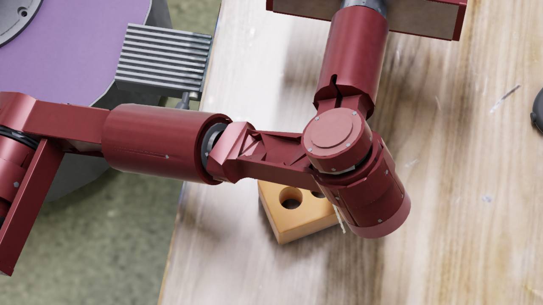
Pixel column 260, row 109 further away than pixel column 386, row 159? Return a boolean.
true

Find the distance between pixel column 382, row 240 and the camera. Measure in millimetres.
1142

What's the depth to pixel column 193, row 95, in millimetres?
1737

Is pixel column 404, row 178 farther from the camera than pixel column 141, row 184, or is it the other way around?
pixel column 141, row 184

